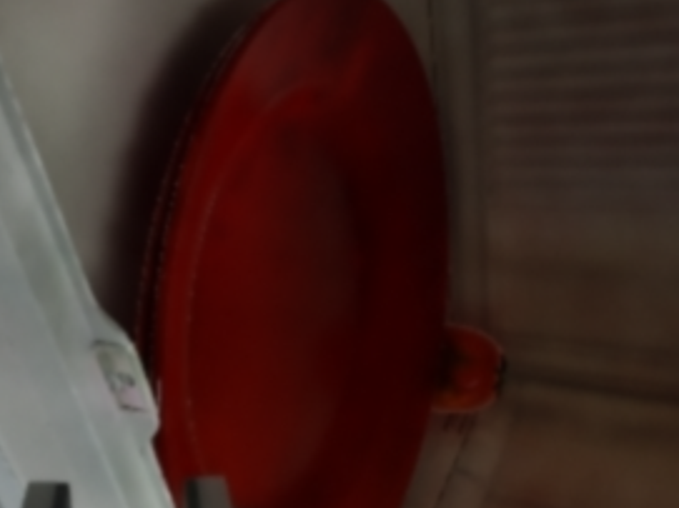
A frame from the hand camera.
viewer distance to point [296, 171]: 347mm
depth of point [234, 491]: 311mm
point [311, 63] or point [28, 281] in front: point [28, 281]
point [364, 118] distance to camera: 374mm
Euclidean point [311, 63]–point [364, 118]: 64mm
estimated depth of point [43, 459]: 206mm
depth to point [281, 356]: 344mm
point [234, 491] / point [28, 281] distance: 175mm
